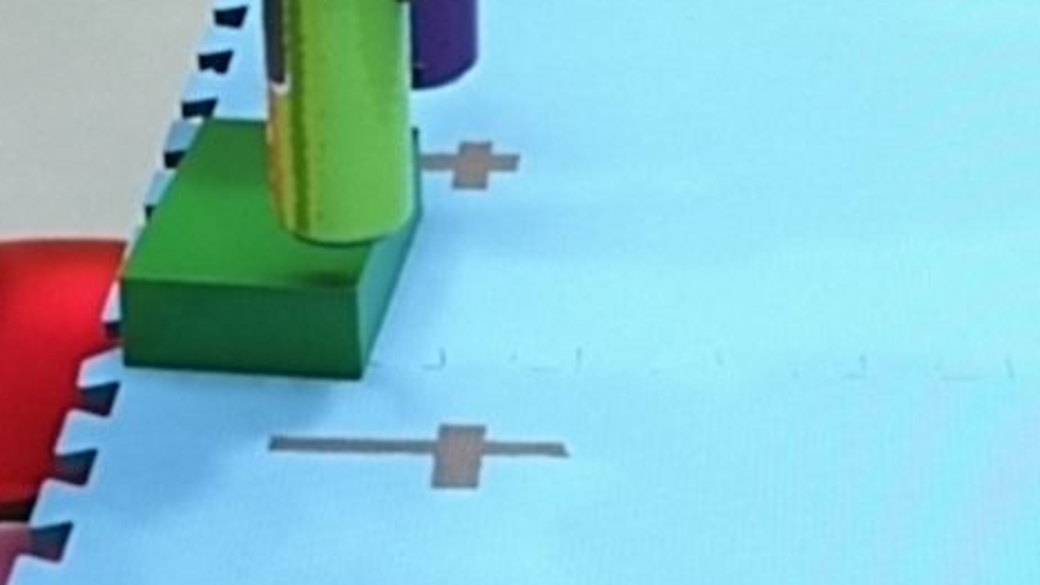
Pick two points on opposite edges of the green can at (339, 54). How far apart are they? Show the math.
Physical size ≈ 5.7 cm
Edges: (263, 59), (407, 51)
Size in the image = √((407 − 263)² + (59 − 51)²) = 144 px
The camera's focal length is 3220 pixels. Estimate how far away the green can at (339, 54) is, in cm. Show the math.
Depth = focal length × physical size ÷ size in the image = 3220 × 5.7 ÷ 144 = 127.5 cm
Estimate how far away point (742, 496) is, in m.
1.280
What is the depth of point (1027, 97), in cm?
158.0
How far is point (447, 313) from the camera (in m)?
1.417
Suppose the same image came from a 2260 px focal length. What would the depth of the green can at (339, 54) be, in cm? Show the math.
Depth = focal length × physical size ÷ size in the image = 2260 × 5.7 ÷ 144 = 89.5 cm
